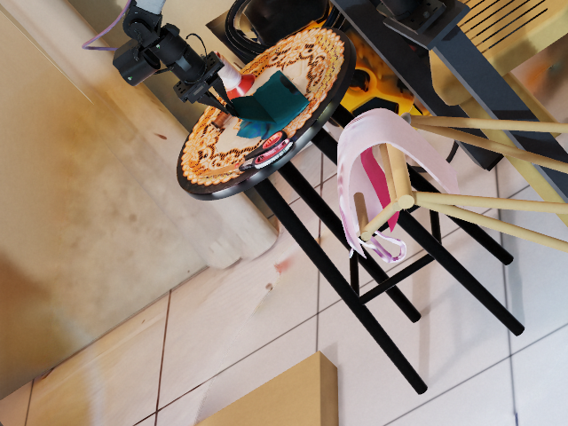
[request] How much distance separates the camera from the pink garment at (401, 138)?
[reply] Approx. 3.34 m
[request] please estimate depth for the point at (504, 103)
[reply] Approx. 3.65 m
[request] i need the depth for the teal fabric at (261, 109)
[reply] Approx. 3.73 m
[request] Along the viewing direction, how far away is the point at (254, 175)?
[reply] Approx. 3.62 m
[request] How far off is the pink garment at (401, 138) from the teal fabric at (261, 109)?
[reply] Approx. 0.46 m
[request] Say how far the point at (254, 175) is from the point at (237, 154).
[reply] Approx. 0.11 m
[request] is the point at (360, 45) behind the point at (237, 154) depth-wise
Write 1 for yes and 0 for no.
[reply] 1
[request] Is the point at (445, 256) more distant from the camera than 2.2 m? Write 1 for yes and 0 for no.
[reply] 1
